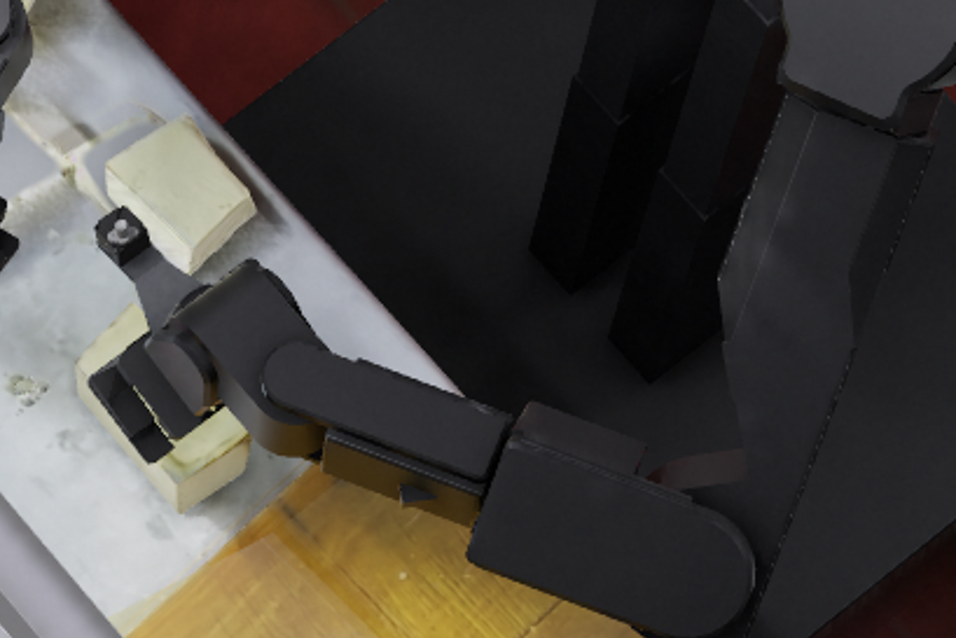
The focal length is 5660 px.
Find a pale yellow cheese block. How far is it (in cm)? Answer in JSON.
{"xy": [155, 171], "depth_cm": 372.2}
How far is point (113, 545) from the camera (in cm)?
370.1
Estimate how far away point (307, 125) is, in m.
4.43
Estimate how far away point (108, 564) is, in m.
3.70
